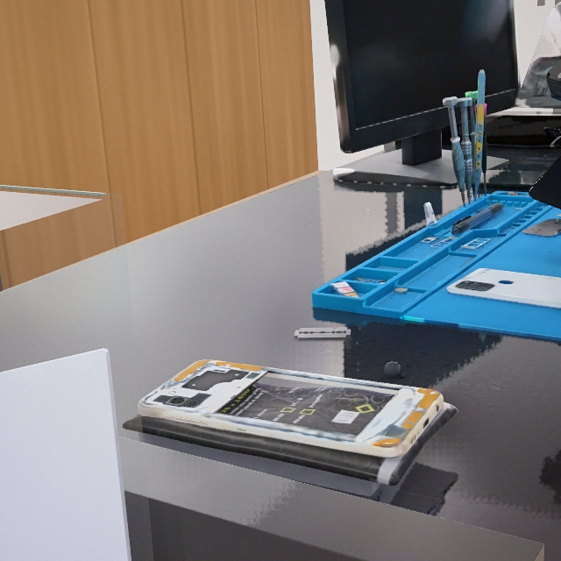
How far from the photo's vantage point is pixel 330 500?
40.7 centimetres

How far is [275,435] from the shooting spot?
517 mm

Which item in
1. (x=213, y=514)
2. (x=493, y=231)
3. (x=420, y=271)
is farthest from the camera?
(x=493, y=231)

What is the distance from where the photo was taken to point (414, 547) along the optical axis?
0.370 meters

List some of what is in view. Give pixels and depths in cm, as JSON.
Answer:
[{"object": "razor blade", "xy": [339, 328], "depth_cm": 75.4}, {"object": "grey screwdriver", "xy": [458, 153], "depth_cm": 106.2}, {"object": "white phone back cover", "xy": [536, 287], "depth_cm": 80.4}]

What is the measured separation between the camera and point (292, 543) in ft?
1.250

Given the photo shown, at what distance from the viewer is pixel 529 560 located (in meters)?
0.357

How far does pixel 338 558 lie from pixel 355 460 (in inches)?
4.86

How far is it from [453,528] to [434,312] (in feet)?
1.319

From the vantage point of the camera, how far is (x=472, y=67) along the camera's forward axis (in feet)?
4.497

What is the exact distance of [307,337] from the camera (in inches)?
29.13

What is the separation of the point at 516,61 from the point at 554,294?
30.33 inches

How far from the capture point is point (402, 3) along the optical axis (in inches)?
48.39

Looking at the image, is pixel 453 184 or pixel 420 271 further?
pixel 453 184

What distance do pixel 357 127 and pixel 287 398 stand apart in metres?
0.657

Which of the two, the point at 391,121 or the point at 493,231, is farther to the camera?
the point at 391,121

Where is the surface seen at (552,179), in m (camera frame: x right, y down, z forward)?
(0.246, -0.092, 0.884)

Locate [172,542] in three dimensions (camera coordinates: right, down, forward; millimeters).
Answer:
(-46, 112, 419)
